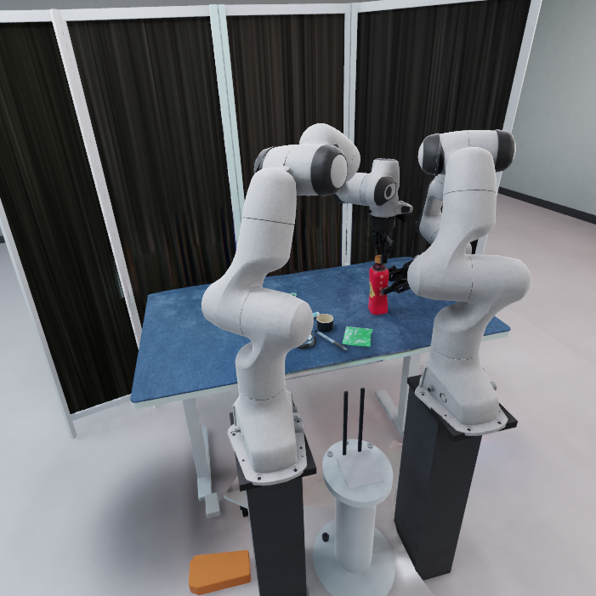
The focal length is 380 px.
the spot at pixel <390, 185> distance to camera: 1.122 m
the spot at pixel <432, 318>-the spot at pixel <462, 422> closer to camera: the spot at pixel <462, 422>
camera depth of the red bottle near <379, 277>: 1.342 m
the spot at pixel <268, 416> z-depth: 0.875 m
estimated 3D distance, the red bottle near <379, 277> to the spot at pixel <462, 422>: 0.528 m
